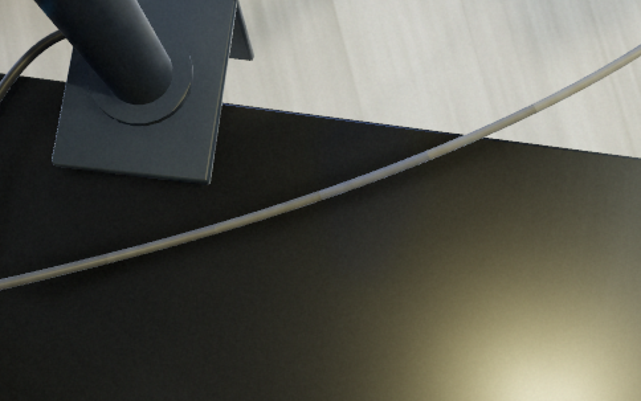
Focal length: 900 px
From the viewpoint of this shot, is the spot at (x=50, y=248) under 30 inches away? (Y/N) Y.
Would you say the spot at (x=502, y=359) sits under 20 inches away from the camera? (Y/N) Y.
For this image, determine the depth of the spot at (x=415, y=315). ~15.1 inches.
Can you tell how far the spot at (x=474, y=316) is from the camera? ~15.1 inches.
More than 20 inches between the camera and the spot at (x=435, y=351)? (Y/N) N.
